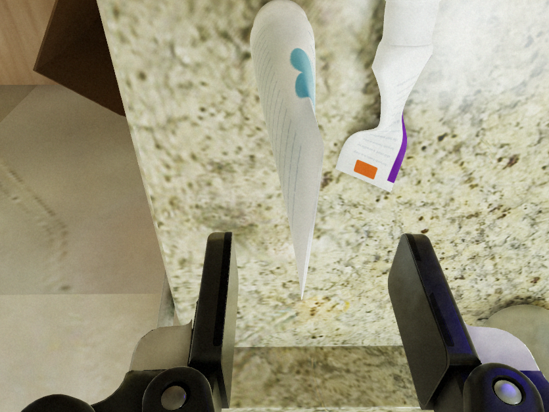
From where this photo was taken, how far away is the surface at x=391, y=161?
[A] 31 centimeters
[B] 62 centimeters
A

The small white tube at x=404, y=27 nearer to the lens than the white squeeze tube at x=274, y=74?
[A] No
[B] Yes
A

which is deeper the surface at x=384, y=51 or the surface at x=223, y=326
[A] the surface at x=384, y=51
[B] the surface at x=223, y=326
A

Let me know whether the surface at x=185, y=347 is farther from the camera than 4 centimeters.
[A] Yes
[B] No
A

What's the spatial distance between the small white tube at x=404, y=27 and the surface at x=234, y=263?
[A] 40 centimeters
[B] 10 centimeters
[C] 20 centimeters
C

